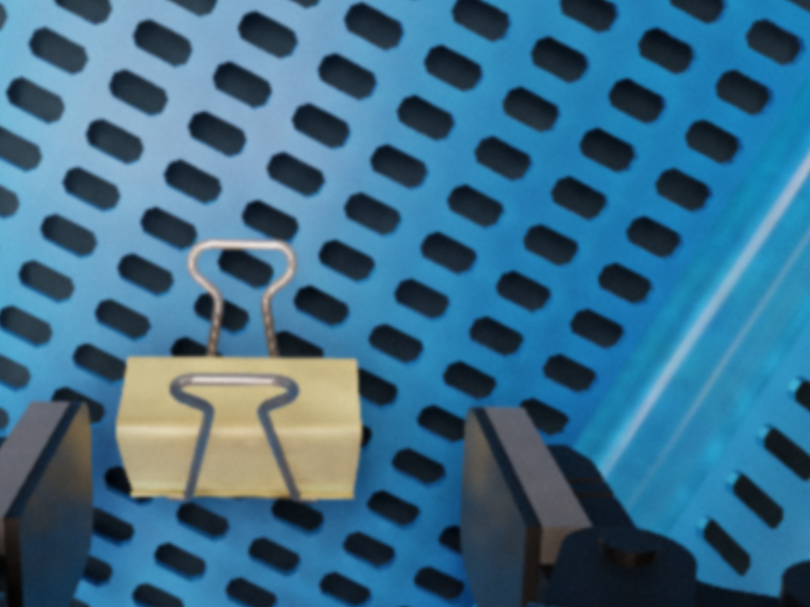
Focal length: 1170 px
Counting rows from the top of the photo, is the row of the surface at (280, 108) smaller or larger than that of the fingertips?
Smaller.

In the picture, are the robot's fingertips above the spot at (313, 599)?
Yes.

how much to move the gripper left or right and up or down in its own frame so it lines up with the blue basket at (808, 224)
71 mm to the right / 32 mm up.

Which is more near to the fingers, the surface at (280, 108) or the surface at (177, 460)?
The surface at (177, 460).

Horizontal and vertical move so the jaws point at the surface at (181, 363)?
13 mm to the left / 12 mm up.

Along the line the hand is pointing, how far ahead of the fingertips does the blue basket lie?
About 16 mm.

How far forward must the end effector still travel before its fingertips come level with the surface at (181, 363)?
About 14 mm.

